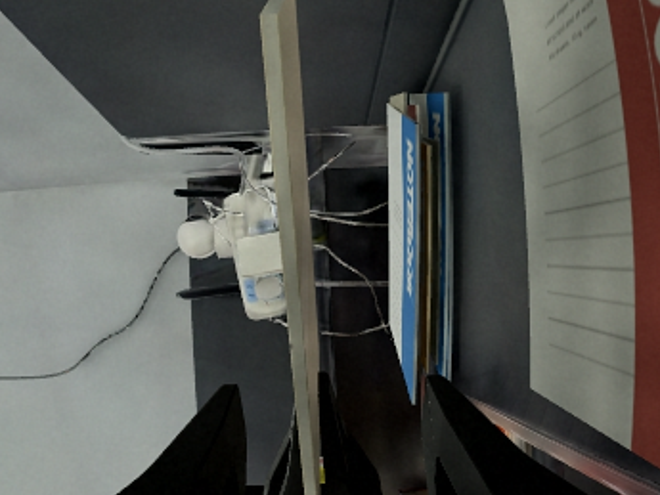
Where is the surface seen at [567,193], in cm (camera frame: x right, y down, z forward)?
(9.1, -2.1, 22.8)

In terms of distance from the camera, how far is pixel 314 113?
70.6cm

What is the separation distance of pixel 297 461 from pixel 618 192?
13.8 centimetres

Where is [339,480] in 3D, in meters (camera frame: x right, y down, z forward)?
(0.004, 0.080, 0.204)

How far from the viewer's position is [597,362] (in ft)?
0.67

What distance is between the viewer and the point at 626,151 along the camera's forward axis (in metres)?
0.18

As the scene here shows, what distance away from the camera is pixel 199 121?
707 mm

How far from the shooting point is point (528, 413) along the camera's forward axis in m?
0.35

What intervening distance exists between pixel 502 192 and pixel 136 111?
0.43 m

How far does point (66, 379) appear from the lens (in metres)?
1.15

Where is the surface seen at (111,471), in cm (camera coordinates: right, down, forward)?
(-42.8, 44.3, 112.9)

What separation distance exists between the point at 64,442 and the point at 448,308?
3.088 ft

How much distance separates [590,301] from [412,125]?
296 millimetres

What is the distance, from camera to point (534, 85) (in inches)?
9.98

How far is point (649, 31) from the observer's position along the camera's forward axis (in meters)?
0.15

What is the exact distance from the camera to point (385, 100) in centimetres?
67.3
